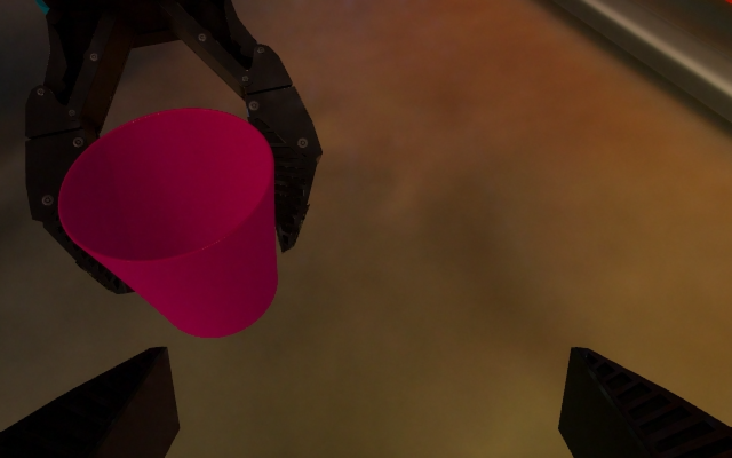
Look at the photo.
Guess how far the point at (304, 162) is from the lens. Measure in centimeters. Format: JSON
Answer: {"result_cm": 23.3}
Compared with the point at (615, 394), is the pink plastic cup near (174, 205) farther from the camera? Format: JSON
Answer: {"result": true}
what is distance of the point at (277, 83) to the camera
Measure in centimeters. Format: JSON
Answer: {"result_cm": 23.4}
